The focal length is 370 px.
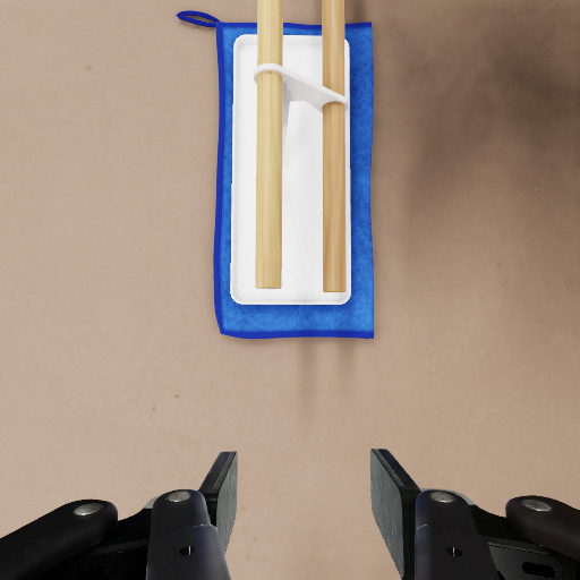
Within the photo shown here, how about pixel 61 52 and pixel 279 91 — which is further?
pixel 61 52

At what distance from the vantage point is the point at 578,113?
0.35 meters

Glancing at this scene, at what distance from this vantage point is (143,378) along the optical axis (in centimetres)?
33.3

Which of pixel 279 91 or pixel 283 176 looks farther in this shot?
pixel 283 176

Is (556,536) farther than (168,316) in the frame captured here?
No

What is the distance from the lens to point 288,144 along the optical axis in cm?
33.9

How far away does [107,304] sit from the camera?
1.105ft

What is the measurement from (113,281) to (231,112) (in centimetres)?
19.0

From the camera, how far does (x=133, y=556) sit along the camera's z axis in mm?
77

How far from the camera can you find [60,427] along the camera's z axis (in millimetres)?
329

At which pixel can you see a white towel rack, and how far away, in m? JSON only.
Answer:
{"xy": [289, 136], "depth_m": 0.339}

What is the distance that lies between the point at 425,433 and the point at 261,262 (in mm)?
241

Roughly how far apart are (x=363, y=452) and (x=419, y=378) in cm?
8.3

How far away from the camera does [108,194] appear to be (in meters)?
0.34

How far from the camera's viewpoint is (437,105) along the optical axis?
35.3 centimetres

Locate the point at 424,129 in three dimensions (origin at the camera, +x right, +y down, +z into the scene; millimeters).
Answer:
(127, -152, 351)

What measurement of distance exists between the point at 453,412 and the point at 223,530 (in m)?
0.29

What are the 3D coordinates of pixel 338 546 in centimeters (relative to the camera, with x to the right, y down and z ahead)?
(4.2, 22.5, 32.5)
